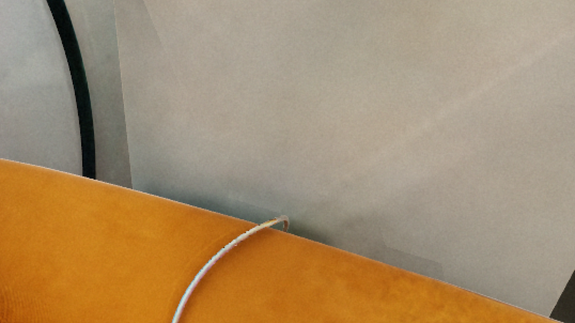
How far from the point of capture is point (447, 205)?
2.143ft

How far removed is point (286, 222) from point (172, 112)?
15.4cm

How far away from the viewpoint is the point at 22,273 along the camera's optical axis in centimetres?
61.9

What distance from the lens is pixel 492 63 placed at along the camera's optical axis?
56.1cm

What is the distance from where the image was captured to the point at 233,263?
61.7cm

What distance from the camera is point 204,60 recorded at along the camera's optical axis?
0.655 meters

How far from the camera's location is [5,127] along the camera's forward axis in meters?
0.955

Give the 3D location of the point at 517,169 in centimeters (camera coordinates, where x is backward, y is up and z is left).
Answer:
(-60.6, -0.8, -19.4)

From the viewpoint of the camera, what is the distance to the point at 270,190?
28.33 inches

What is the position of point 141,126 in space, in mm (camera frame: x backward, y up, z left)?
(-731, 34, 148)

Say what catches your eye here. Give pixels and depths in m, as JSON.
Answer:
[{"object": "thin cable", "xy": [244, 235], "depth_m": 0.620}]

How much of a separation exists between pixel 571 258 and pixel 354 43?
0.276 metres

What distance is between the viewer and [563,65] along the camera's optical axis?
54.2 centimetres
